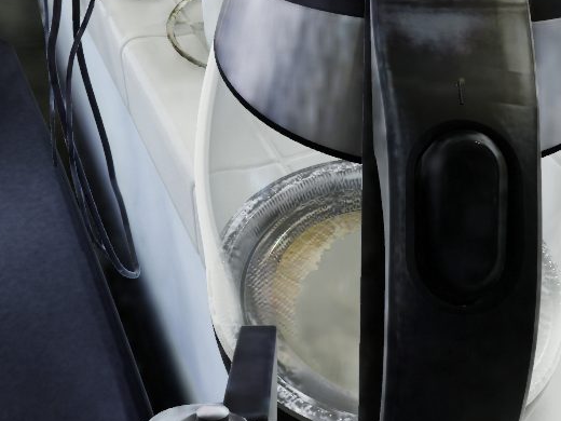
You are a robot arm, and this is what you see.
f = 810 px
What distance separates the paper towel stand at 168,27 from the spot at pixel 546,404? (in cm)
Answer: roughly 37.0 cm
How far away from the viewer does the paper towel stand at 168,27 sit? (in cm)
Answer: roughly 58.3 cm
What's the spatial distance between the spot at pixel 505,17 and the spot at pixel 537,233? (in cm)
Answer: roughly 5.6 cm
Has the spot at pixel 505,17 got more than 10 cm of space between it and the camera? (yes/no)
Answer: yes
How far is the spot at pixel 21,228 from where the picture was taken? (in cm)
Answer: roughly 89.8 cm
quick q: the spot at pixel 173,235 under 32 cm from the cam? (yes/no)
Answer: no
